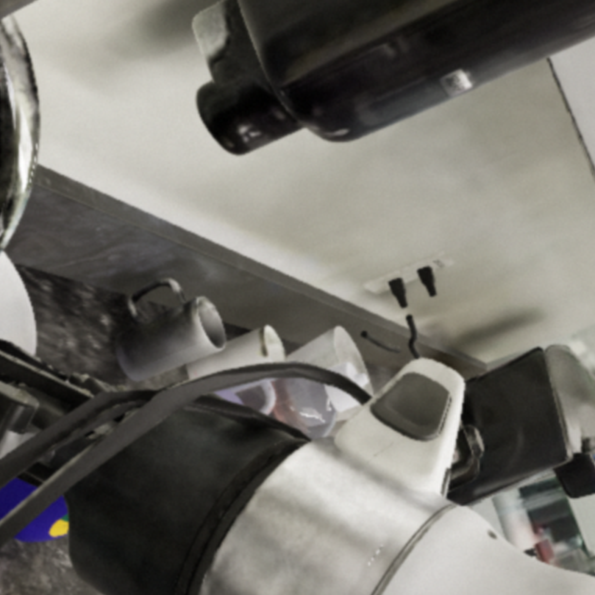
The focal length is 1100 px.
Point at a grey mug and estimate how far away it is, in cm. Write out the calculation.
Position in the image: (142, 342)
Edge pixels: (114, 342), (213, 305)
Size in the image = sqrt((213 - 114)^2 + (342 - 305)^2) = 106 px
Physical size ≈ 10.0 cm
Depth = focal length * physical size / size in the image = 1100 * 10.0 / 106 = 103.8 cm
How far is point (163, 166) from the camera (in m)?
0.878
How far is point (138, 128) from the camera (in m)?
0.800
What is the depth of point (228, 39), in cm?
62.0
